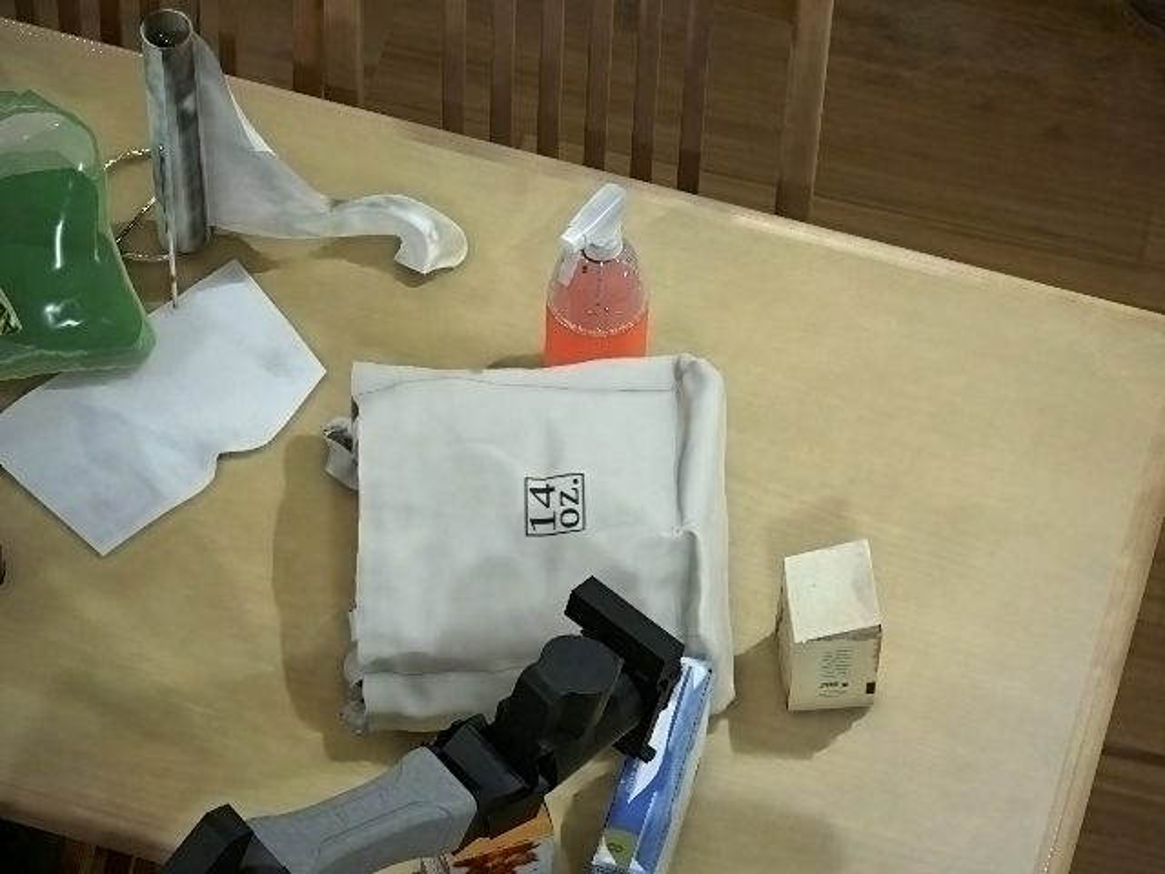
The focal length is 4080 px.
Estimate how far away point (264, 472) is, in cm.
342.2
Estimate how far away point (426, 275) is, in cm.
354.0
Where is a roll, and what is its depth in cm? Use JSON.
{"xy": [201, 119], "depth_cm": 341.2}
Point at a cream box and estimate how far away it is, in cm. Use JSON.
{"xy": [816, 674], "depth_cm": 325.8}
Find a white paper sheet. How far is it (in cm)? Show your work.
Location: (232, 355)
Edges: (34, 495), (291, 325)
Apparent size = sqrt((291 - 34)^2 + (495 - 325)^2) = 308 px
Physical size ≈ 27.1 cm
Distance from the camera = focal length * physical size / apparent size = 4080 * 27.1 / 308 = 359.0 cm
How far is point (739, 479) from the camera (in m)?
3.430
